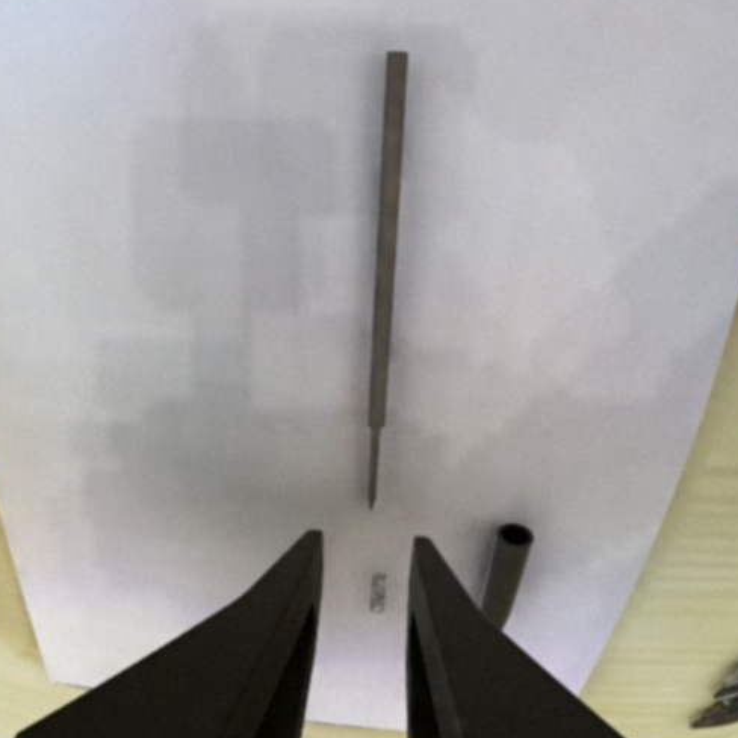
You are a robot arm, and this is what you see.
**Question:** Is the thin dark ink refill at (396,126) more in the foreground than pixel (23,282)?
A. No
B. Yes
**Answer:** B

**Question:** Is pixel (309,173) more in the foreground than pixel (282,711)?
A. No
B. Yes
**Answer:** A

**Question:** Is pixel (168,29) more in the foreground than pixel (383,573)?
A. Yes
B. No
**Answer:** A

